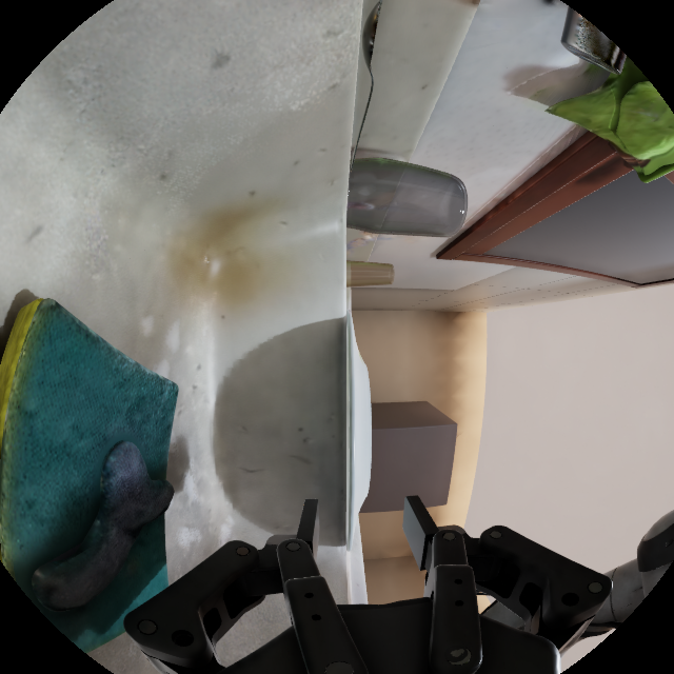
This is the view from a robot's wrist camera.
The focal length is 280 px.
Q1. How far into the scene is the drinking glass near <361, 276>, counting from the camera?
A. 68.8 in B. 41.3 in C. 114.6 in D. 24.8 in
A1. D

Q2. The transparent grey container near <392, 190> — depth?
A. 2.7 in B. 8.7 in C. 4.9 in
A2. B

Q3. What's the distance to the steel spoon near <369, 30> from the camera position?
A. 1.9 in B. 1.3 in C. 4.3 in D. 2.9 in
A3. D

